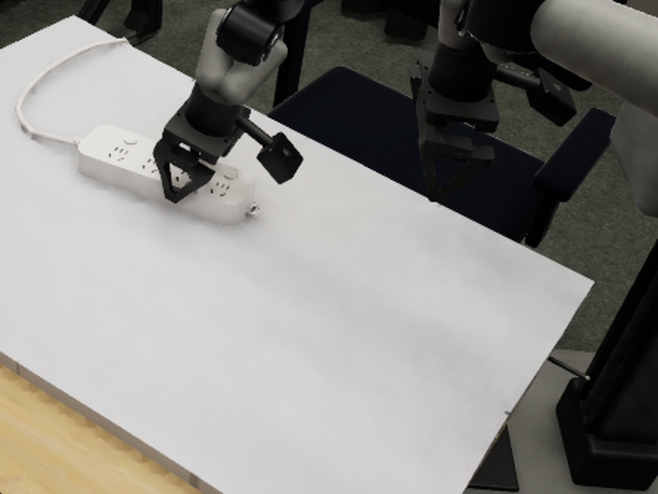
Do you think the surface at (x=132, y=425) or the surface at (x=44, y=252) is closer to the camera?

surface at (x=132, y=425)

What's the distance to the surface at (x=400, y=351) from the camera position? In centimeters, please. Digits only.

95.4

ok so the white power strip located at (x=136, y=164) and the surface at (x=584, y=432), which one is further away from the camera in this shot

surface at (x=584, y=432)

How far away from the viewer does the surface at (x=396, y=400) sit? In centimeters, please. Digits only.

90.4

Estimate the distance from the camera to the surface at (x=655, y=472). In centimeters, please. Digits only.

143.1

